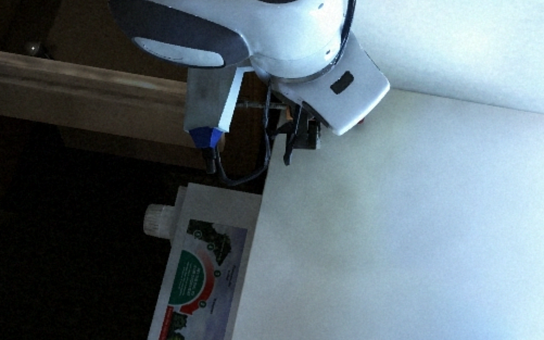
Seen from the camera, the spot at (x=337, y=276) lies at a depth of 81.5 centimeters.
From where the picture was taken, the spot at (x=509, y=233) is about 84.2 centimeters away.
The camera is separated from the spot at (x=212, y=176) by 174.3 centimeters.
Of the two, the spot at (x=37, y=203) and the spot at (x=435, y=186), the farther is the spot at (x=37, y=203).
The depth of the spot at (x=363, y=140) is 89.2 centimeters.
Measured in 3D, the distance from the spot at (x=337, y=276) to the spot at (x=509, y=233) is 19.4 centimeters.
Seen from the camera, the spot at (x=429, y=186) lies at a depth of 86.7 centimeters.
